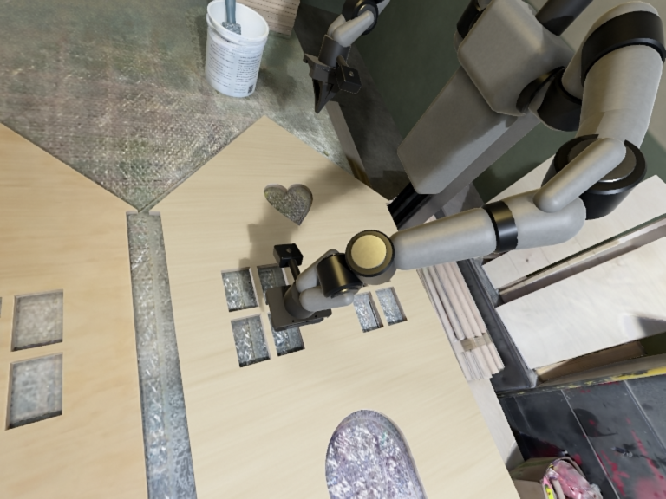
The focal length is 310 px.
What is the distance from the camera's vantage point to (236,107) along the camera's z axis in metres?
0.925

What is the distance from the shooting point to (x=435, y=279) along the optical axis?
133.6 centimetres

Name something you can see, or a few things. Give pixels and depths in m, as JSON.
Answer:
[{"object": "white bucket", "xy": [228, 77], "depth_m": 0.888}]

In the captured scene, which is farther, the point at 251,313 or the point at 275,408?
the point at 251,313

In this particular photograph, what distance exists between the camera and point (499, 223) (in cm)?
36.3

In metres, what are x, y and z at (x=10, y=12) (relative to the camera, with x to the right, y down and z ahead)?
(-0.800, -0.589, 0.776)

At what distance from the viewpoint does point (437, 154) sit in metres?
0.775

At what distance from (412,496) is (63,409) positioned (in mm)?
624

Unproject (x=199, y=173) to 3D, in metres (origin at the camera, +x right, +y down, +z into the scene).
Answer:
(-0.322, -0.182, 0.750)

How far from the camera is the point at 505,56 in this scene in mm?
580

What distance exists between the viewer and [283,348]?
647 millimetres

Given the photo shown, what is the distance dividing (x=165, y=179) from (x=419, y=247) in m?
0.622

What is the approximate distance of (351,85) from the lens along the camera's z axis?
588 mm

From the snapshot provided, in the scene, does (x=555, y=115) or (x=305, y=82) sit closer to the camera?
(x=555, y=115)

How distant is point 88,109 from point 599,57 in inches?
39.07

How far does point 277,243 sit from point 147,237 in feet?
0.887

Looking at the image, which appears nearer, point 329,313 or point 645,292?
point 329,313

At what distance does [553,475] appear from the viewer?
1013 mm
